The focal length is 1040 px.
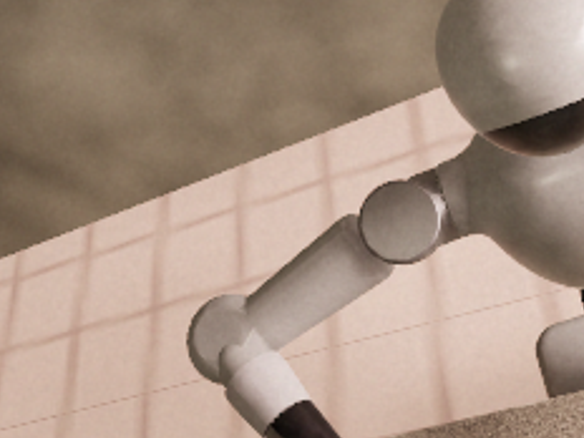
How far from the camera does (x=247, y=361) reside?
1.360 m

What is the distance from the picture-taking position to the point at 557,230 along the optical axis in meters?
1.227

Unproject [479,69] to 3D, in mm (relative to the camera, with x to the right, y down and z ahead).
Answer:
(178, -141, 1000)

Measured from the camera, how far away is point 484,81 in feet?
3.282

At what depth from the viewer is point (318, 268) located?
1345 mm

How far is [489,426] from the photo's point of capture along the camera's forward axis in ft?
5.309

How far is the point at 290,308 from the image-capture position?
135.8 centimetres

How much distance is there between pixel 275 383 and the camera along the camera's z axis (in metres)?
1.332

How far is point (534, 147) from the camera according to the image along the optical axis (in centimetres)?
105.9

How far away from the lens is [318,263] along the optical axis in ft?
4.416
